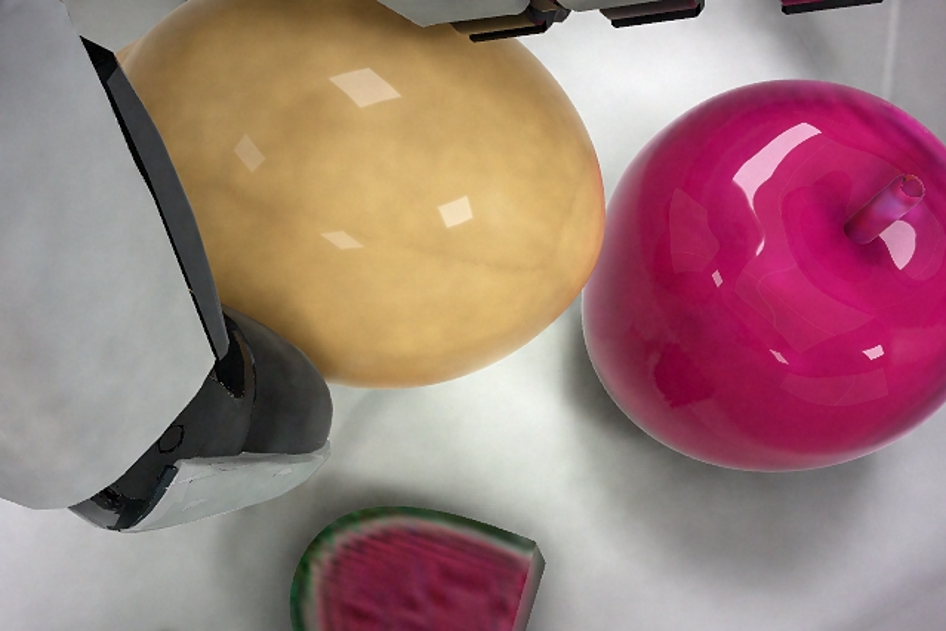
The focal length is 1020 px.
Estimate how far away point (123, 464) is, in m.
0.101
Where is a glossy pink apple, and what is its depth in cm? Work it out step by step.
Position in the image: (775, 354)
Edge pixels: (780, 79), (780, 472)
Apparent size = 472 − 79 = 393 px
Real size ≈ 7.8 cm
Distance from the camera = focal length × real size / apparent size = 1020 × 7.8 / 393 = 20.2 cm
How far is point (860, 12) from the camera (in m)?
0.273
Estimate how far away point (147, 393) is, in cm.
9.8
